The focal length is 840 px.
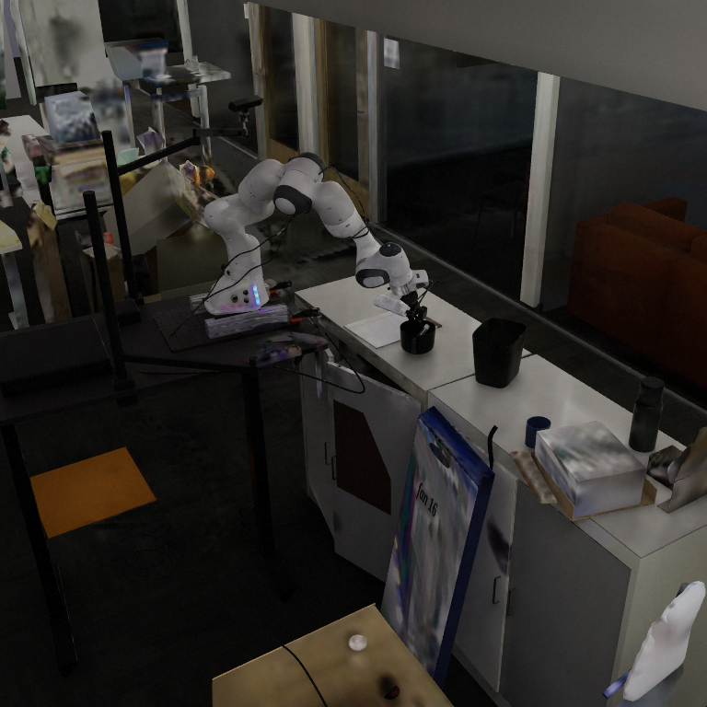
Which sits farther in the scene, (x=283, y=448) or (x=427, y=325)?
(x=283, y=448)

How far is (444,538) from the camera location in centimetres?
258.7

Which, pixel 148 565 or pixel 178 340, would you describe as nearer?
pixel 178 340

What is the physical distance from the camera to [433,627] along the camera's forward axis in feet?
8.764

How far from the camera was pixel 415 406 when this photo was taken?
2848 mm

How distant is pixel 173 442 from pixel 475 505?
2337mm

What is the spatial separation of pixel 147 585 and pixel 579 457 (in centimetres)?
203.1

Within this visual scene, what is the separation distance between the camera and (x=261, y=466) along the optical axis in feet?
10.861

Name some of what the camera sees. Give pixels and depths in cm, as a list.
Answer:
- black bottle [642, 412]: 239.5 cm
- large blue box [416, 578]: 276.5 cm
- cardboard packaging [534, 476]: 230.9 cm
- flat black box [50, 357]: 267.6 cm
- black trash bin [500, 367]: 272.5 cm
- white box [596, 451]: 225.5 cm

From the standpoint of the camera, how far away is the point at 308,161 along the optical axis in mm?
2568

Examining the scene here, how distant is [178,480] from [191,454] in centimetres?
21.9

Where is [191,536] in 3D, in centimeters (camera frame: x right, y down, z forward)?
(-72.0, 81.0, 374.4)

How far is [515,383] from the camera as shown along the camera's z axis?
280.6 cm

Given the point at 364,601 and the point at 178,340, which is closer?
the point at 178,340

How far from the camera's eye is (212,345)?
9.345 ft

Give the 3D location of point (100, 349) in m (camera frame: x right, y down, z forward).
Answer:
(-0.813, -0.013, 2.717)

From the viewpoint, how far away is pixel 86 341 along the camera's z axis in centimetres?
276.3

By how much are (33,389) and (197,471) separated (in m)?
1.632
